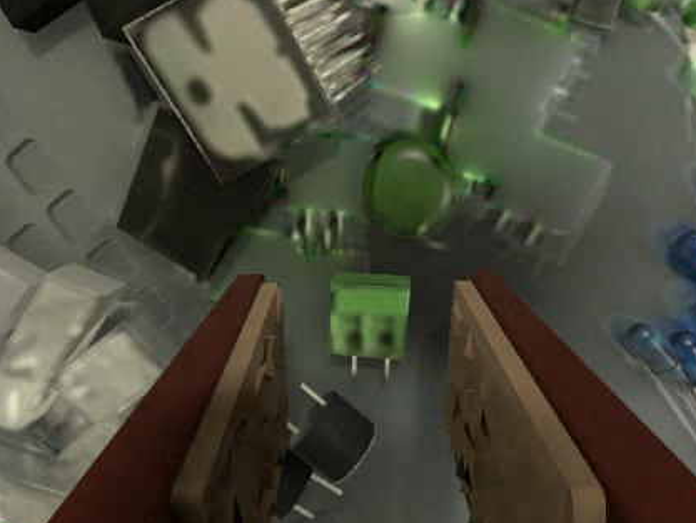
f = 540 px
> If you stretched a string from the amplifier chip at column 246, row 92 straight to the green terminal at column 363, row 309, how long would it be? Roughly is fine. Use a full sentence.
Between the amplifier chip at column 246, row 92 and the green terminal at column 363, row 309, the distance is 4 cm.
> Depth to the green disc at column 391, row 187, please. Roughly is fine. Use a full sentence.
The depth of the green disc at column 391, row 187 is 8 cm.
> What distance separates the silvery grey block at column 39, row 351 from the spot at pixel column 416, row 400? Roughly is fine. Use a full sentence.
The Euclidean distance from the silvery grey block at column 39, row 351 to the spot at pixel column 416, row 400 measures 6 cm.
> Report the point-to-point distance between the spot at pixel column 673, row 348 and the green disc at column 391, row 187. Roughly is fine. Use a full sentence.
The spot at pixel column 673, row 348 and the green disc at column 391, row 187 are 5 cm apart.
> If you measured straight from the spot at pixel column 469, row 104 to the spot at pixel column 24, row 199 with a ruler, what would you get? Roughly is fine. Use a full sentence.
The vector from the spot at pixel column 469, row 104 to the spot at pixel column 24, row 199 has a length of 8 cm.
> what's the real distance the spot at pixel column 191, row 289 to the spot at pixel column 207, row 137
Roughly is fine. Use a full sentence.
Taking depth into account, the spot at pixel column 191, row 289 and the spot at pixel column 207, row 137 are 3 cm apart.
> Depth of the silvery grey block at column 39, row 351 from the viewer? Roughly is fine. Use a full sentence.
The distance between the camera and the silvery grey block at column 39, row 351 comes out to 9 cm.
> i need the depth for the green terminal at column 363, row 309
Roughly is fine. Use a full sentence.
The estimated depth of the green terminal at column 363, row 309 from the camera is 8 cm.
